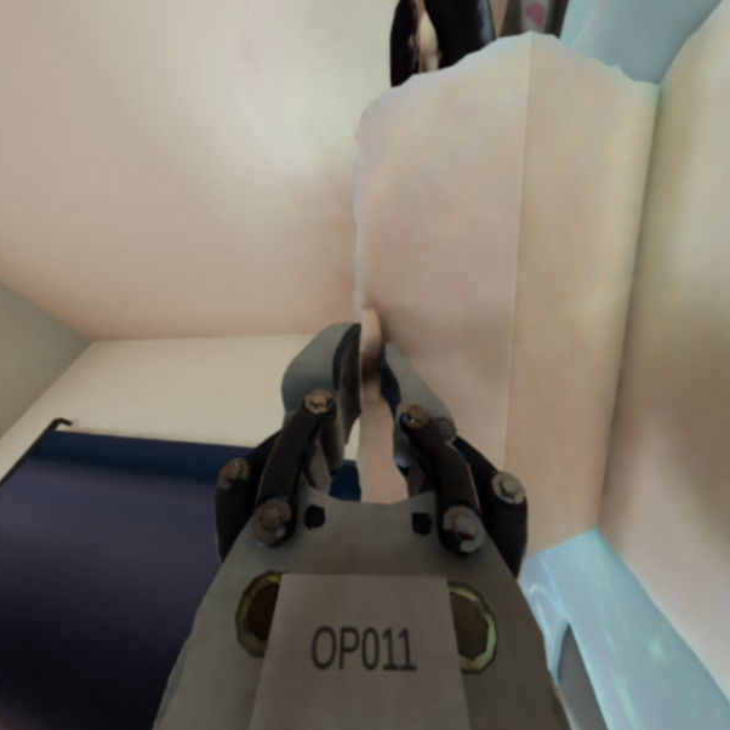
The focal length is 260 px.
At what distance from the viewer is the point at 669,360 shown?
108mm

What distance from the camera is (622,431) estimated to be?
0.134 metres

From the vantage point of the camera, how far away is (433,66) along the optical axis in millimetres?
309

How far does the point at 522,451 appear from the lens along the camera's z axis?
0.411 feet

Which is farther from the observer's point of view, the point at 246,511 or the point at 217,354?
the point at 217,354

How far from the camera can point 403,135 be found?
0.375ft

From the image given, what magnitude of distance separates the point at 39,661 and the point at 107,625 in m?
0.133

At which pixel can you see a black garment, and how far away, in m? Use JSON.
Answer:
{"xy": [399, 68], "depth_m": 0.360}

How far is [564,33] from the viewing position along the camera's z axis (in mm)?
206

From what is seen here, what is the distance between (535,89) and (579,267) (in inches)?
2.72

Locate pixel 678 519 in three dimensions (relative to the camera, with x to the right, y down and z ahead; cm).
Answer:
(12.2, 6.1, 10.3)

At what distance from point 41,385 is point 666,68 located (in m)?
1.954

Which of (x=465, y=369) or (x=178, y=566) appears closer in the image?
(x=465, y=369)

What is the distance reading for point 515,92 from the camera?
9.8 cm

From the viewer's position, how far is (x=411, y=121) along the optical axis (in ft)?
0.369

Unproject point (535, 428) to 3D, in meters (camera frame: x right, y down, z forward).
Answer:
(0.081, 0.031, 0.125)

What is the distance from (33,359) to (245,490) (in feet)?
5.982

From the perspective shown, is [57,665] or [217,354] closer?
[57,665]
